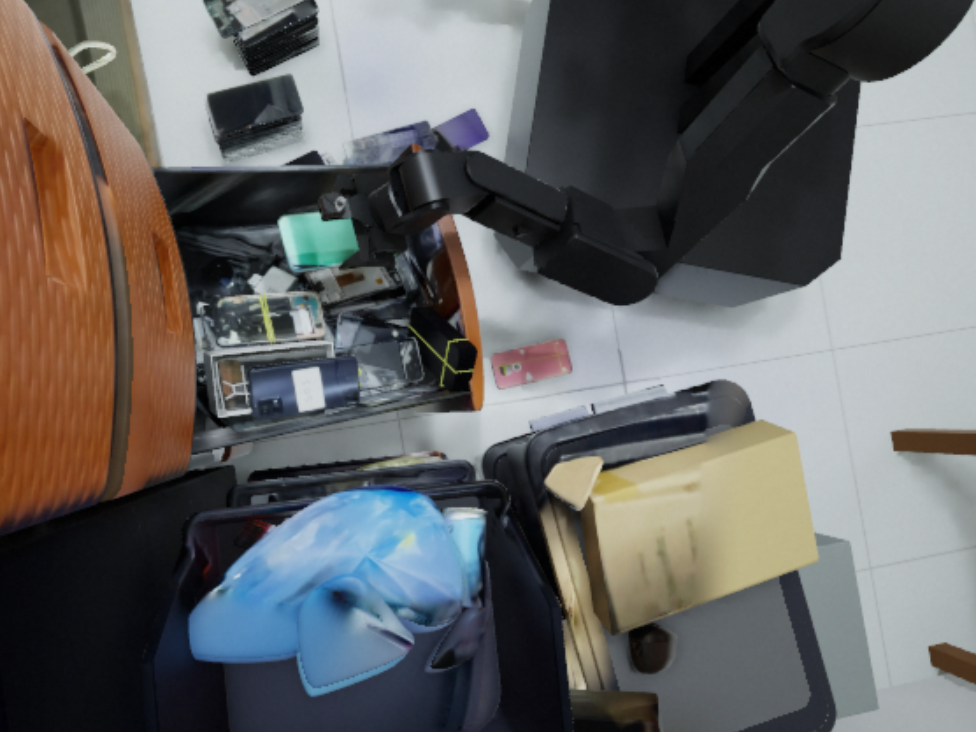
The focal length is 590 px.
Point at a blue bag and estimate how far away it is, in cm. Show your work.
Position in the image: (250, 613)
Edge pixels: (203, 596), (454, 547)
Span in the image = sqrt((454 - 203)**2 + (596 - 547)**2) = 256 px
Real span ~ 26.8 cm
Depth = focal length * real span / span in the image = 590 * 26.8 / 256 = 61.8 cm
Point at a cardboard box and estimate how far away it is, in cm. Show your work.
Position in the image: (680, 497)
Edge pixels: (584, 549), (803, 470)
Span in the image = sqrt((803 - 584)**2 + (549 - 470)**2) = 233 px
Real span ~ 26.0 cm
Depth = focal length * real span / span in the image = 590 * 26.0 / 233 = 65.8 cm
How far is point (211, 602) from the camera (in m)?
0.61
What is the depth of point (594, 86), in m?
1.04
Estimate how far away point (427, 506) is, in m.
0.68
